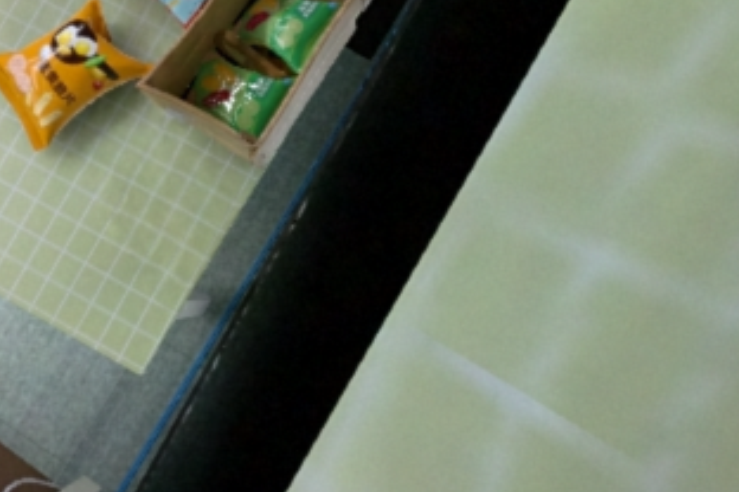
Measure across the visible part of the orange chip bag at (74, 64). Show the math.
Actual span ≈ 18.8 cm
Opposite edges: (11, 105), (110, 41)
Span in the image = √((110 - 11)² + (105 - 41)²) = 118 px
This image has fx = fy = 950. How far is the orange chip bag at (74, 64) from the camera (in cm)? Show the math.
Depth = focal length × actual span / span in the image = 950 × 18.8 / 118 = 151.4 cm
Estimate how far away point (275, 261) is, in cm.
217.1
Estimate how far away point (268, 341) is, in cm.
214.0
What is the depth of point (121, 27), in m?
1.534
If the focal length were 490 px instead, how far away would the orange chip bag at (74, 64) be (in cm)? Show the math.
Depth = focal length × actual span / span in the image = 490 × 18.8 / 118 = 78.1 cm
